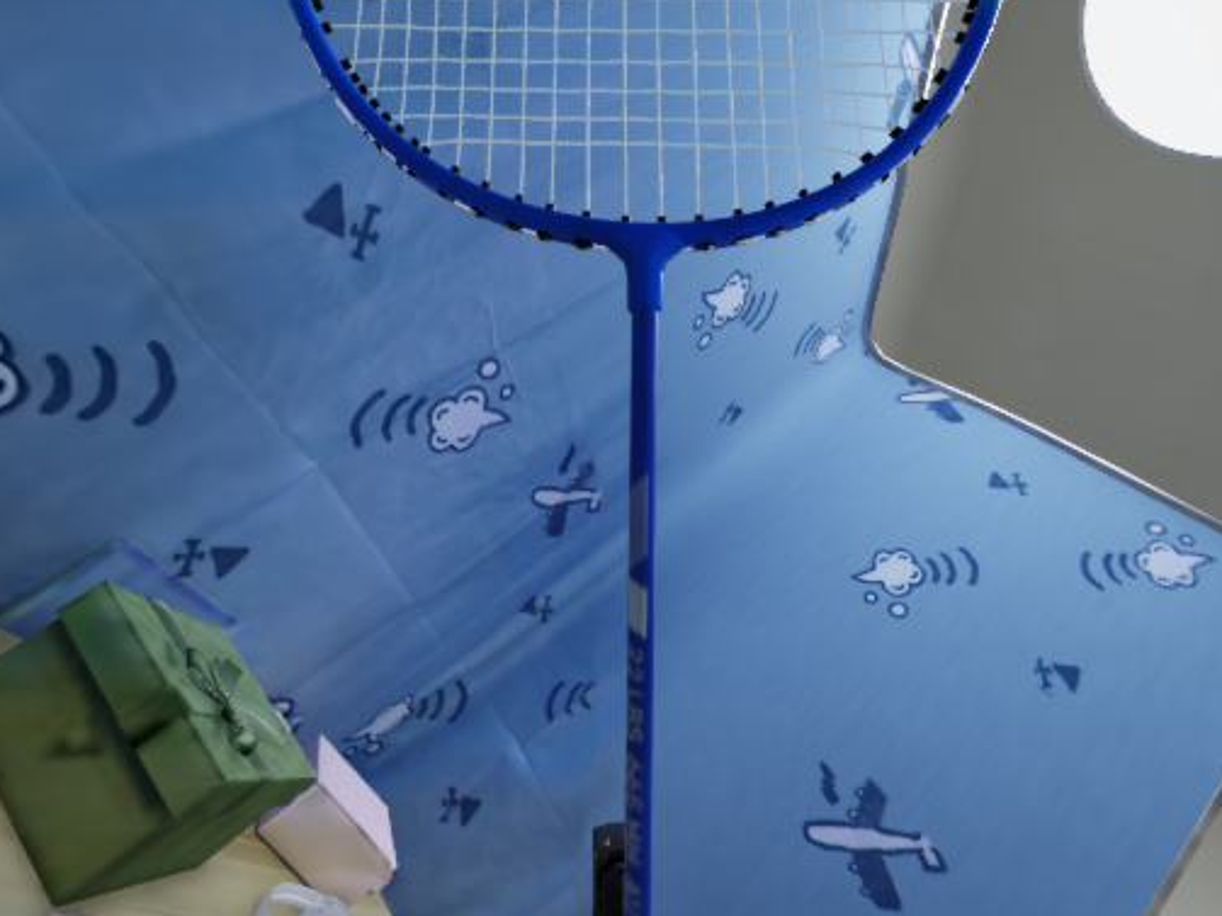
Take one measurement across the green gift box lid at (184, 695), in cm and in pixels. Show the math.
Real span: about 17.4 cm
Edge pixels: (116, 583), (253, 808)
Apparent span = sqrt((253 - 116)^2 + (808 - 583)^2) = 263 px
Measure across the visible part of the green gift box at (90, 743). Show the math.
Real span: about 17.9 cm
Edge pixels: (26, 639), (172, 874)
Apparent span = sqrt((172 - 26)^2 + (874 - 639)^2) = 277 px
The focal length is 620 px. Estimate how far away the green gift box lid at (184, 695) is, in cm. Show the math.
Distance from the camera = focal length * real span / apparent span = 620 * 17.4 / 263 = 41.0 cm
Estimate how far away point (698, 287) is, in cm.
77.7
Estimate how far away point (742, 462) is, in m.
1.079
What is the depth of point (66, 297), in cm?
37.4
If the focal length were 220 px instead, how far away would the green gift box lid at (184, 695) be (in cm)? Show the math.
Distance from the camera = focal length * real span / apparent span = 220 * 17.4 / 263 = 14.6 cm
